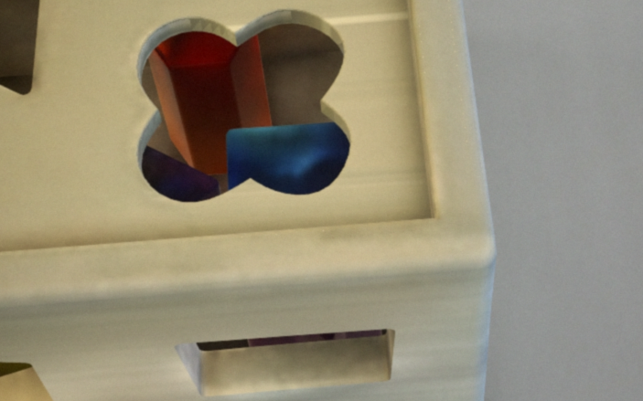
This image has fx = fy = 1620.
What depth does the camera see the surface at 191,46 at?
About 38.2 cm.
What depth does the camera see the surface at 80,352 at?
About 28.8 cm.
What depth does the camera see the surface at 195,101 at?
About 39.4 cm.
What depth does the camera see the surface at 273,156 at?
About 31.8 cm.
